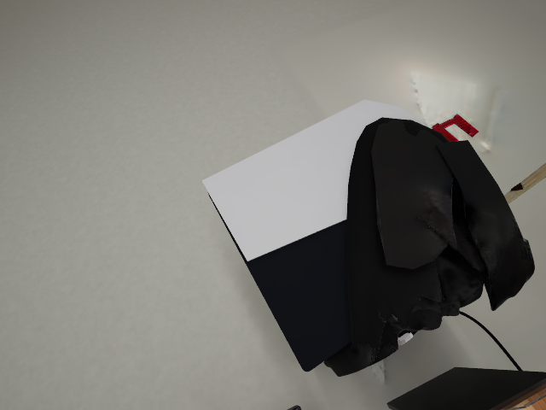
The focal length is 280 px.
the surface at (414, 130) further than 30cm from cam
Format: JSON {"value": true}
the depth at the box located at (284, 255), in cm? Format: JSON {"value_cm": 51.5}
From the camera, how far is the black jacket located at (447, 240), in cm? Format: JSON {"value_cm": 44.6}
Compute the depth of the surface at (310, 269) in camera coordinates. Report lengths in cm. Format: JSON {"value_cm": 49.9}
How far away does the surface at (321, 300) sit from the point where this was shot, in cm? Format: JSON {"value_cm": 47.3}
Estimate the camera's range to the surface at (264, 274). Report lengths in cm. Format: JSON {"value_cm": 50.1}
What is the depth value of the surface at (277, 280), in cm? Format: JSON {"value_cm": 49.4}
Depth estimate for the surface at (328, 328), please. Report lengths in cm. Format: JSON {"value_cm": 45.1}
